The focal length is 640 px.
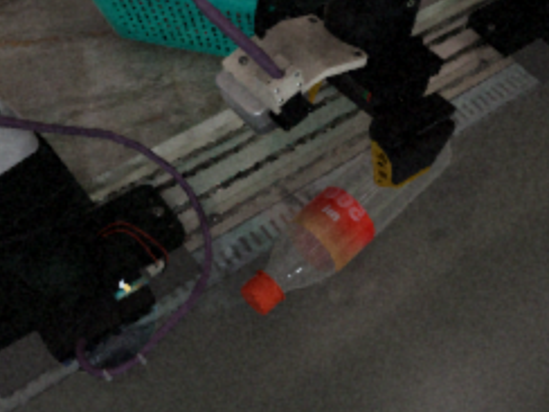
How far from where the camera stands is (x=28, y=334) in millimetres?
558

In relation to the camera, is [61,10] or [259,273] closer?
[259,273]

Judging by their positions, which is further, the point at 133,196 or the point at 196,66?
the point at 196,66

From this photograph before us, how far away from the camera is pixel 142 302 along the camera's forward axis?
22.32 inches

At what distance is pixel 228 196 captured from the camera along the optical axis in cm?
62.5

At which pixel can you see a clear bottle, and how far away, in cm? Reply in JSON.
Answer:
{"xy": [320, 253], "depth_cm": 52.3}

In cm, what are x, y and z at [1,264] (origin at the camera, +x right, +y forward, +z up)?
(-19.3, 49.9, -4.3)

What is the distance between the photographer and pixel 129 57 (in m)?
0.73

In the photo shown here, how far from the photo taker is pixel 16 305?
22.14 inches

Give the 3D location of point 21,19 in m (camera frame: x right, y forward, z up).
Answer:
(-0.271, 0.763, 0.204)

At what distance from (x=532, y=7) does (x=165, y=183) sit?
46.9 centimetres

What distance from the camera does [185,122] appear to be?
67.5 cm

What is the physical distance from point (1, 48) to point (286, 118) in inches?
19.08

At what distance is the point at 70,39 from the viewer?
0.74 meters

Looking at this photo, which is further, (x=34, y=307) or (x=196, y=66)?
(x=196, y=66)

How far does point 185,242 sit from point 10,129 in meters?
0.20

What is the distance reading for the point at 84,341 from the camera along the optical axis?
0.55 metres

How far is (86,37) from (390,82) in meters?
0.46
